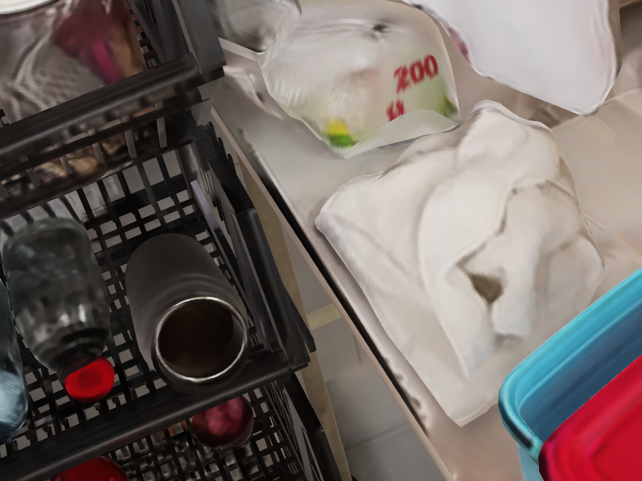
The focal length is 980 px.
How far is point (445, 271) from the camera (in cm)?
51.0
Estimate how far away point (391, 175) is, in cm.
57.0
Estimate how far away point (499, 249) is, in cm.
50.4
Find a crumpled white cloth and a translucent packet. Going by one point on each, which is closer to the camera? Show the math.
Crumpled white cloth: at (455, 212), depth: about 51.7 cm
Translucent packet: at (320, 76), depth: about 65.5 cm
Depths: 51.7 < 65.5
Answer: crumpled white cloth
